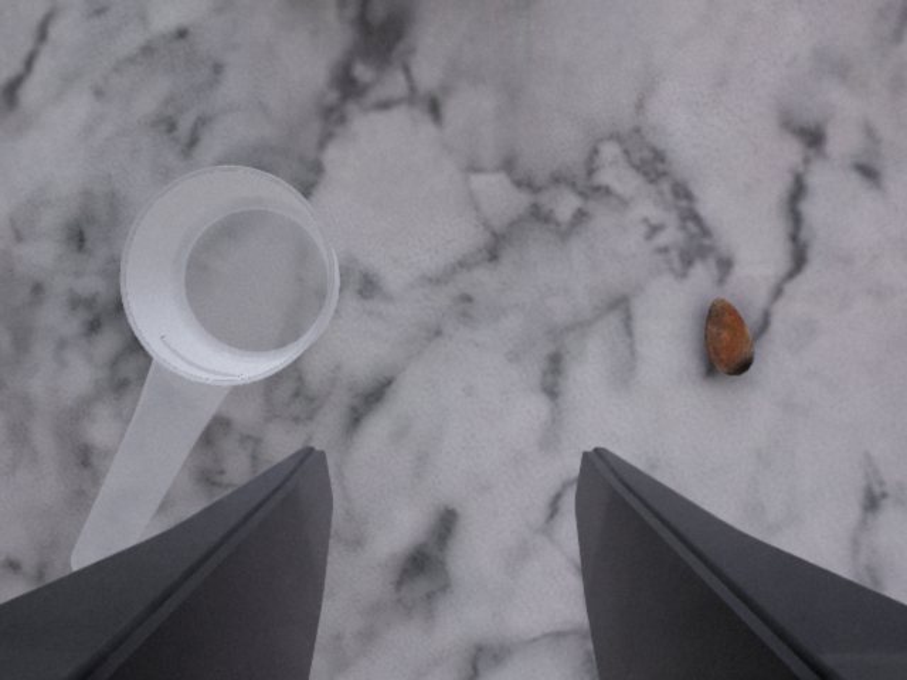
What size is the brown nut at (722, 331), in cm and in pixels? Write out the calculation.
Real span ~ 2.1 cm
Endpoints: (710, 306), (743, 373)
Span in pixels = sqrt((743 - 710)**2 + (373 - 306)**2) = 75 px
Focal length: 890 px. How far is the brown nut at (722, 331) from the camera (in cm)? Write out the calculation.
Distance from the camera = focal length * real span / span in pixels = 890 * 2.1 / 75 = 24.9 cm
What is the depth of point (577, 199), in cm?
24.7
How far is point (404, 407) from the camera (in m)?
0.245
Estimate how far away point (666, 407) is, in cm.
25.2
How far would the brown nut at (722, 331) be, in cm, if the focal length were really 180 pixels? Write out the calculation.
Distance from the camera = focal length * real span / span in pixels = 180 * 2.1 / 75 = 5.0 cm
